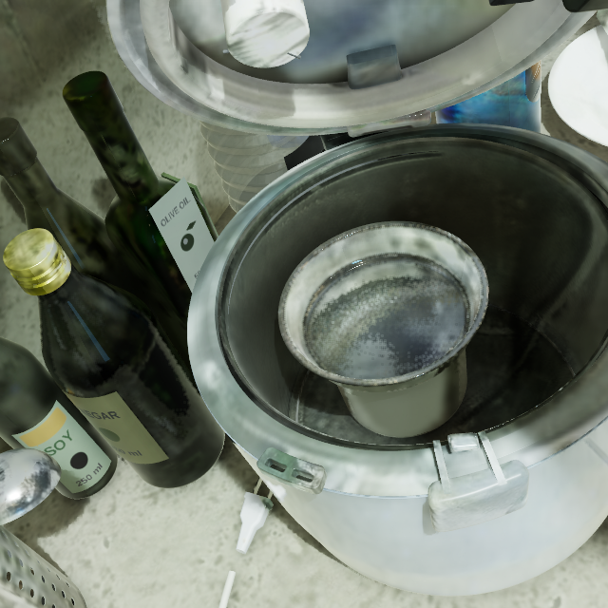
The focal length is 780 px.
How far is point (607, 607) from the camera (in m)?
0.50
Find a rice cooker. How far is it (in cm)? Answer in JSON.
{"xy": [504, 483], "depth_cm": 35.6}
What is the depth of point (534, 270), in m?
0.55
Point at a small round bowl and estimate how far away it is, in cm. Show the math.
Position in the image: (369, 326)
Endpoints: (278, 306), (487, 306)
Span in the image = 487 - 278 = 209 px
Physical span ≈ 13.4 cm
Distance = focal length · physical span / span in the image = 780 · 13.4 / 209 = 50.0 cm
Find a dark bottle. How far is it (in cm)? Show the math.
Position in the image: (159, 389)
Endpoints: (83, 415), (169, 340)
Span in the image = √((169 - 83)² + (415 - 340)²) = 114 px
Physical span ≈ 8.0 cm
Distance = focal length · physical span / span in the image = 780 · 8.0 / 114 = 54.7 cm
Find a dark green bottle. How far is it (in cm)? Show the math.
Position in the image: (165, 247)
Endpoints: (110, 239), (196, 187)
Span in the image = √((196 - 110)² + (239 - 187)²) = 100 px
Physical span ≈ 7.4 cm
Distance = focal length · physical span / span in the image = 780 · 7.4 / 100 = 57.7 cm
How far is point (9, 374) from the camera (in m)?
0.54
